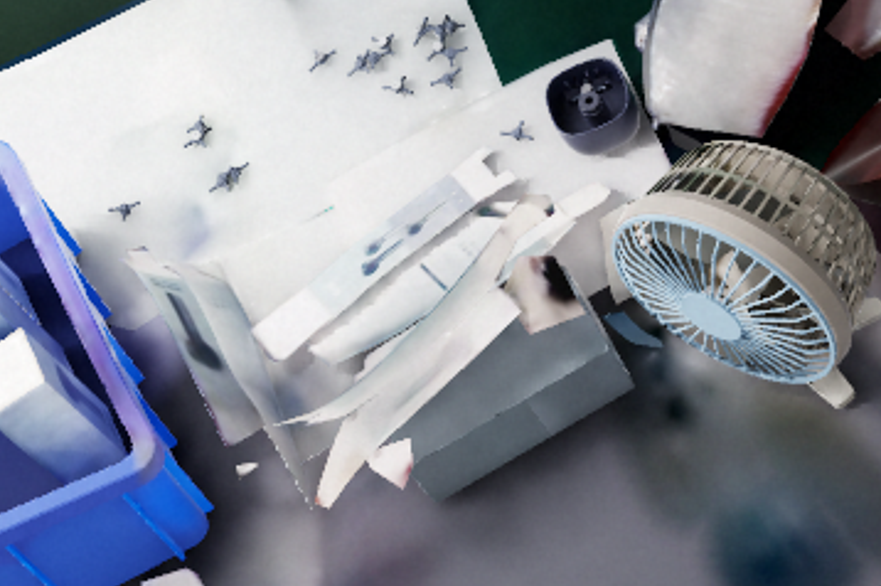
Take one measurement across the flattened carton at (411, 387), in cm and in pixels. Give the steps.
Actual size ~ 29.7 cm
Endpoints: (325, 468), (553, 256)
Size in the image = sqrt((553 - 325)**2 + (468 - 256)**2) = 311 px
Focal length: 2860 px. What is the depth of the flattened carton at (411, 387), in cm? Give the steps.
Distance = focal length * actual size / size in the image = 2860 * 29.7 / 311 = 273.1 cm
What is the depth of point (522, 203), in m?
2.77
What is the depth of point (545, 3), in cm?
307.7
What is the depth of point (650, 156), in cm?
292.9
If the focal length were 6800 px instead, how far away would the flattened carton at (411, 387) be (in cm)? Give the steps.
Distance = focal length * actual size / size in the image = 6800 * 29.7 / 311 = 649.4 cm
